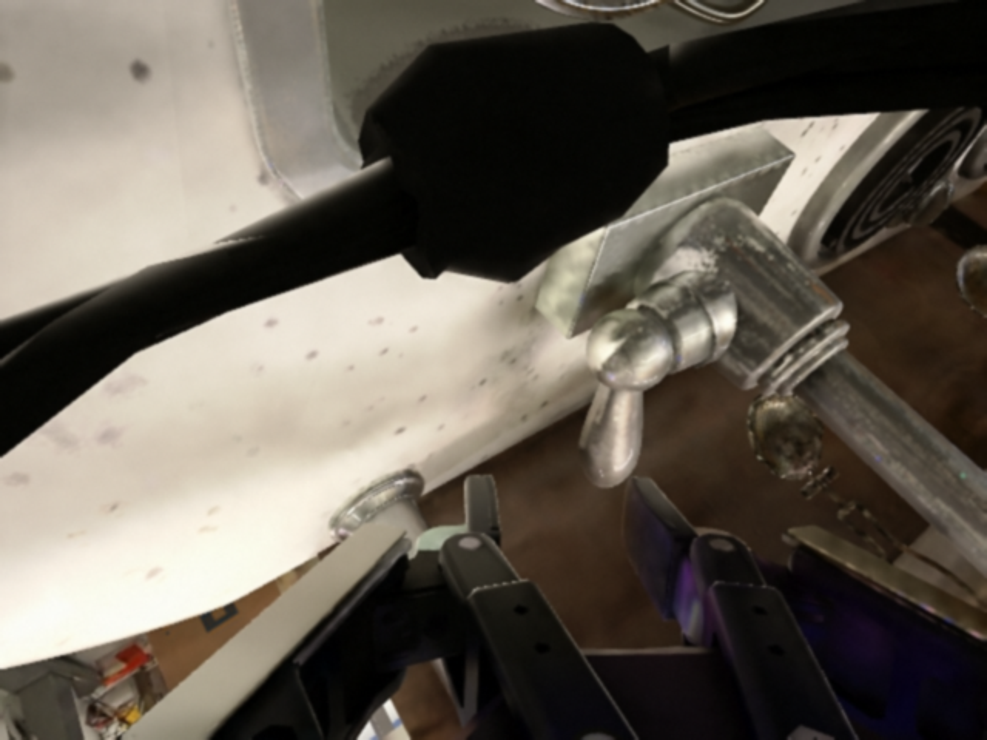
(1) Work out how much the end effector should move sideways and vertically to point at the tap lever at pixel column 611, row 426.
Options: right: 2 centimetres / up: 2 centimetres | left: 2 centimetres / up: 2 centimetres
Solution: right: 2 centimetres / up: 2 centimetres
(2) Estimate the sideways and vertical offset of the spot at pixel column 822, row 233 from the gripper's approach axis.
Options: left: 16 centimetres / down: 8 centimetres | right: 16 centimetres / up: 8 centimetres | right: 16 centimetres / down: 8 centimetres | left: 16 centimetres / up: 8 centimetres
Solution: right: 16 centimetres / up: 8 centimetres
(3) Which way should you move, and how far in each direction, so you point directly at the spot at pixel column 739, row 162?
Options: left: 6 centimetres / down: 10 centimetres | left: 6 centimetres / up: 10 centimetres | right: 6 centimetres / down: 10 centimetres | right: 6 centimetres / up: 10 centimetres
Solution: right: 6 centimetres / up: 10 centimetres
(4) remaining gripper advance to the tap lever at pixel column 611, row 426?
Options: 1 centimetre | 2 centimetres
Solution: 2 centimetres
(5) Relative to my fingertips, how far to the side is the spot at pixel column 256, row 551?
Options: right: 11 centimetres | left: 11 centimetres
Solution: left: 11 centimetres
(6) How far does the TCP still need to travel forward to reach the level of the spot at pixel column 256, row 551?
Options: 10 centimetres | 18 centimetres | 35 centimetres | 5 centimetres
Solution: 5 centimetres
